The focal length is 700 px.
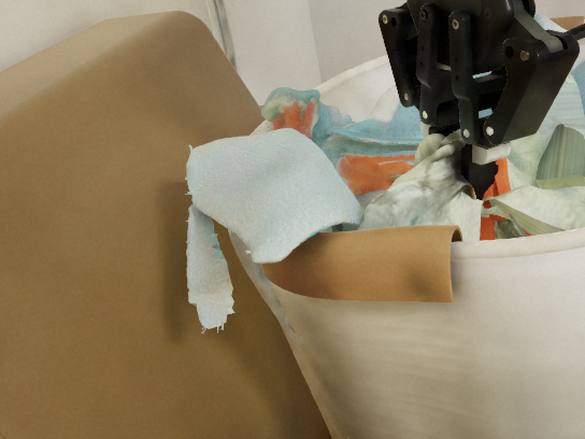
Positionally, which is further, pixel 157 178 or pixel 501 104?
pixel 157 178

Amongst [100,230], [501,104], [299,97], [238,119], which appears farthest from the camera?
[238,119]

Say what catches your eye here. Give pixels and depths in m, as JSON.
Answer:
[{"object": "light blue cloth", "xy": [274, 209], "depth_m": 0.373}]

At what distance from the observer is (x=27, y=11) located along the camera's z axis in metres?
0.703

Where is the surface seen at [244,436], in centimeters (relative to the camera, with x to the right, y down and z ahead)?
(-3.6, 16.5, 53.4)

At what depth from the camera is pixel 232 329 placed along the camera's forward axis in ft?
1.855

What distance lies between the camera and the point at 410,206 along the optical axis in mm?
360

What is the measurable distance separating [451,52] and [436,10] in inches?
1.01

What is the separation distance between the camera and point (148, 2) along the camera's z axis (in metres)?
0.971

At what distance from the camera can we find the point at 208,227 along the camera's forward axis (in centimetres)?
45.3

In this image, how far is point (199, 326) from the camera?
52.5cm

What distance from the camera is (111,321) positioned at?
447 mm

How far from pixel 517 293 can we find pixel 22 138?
1.068ft

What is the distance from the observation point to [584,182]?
403 mm

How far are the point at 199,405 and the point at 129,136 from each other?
21.3 cm

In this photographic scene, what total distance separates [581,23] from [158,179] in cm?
40.5

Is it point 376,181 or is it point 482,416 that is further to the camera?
point 376,181

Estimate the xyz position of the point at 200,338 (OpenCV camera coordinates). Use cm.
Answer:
(-6.8, 8.8, 52.2)
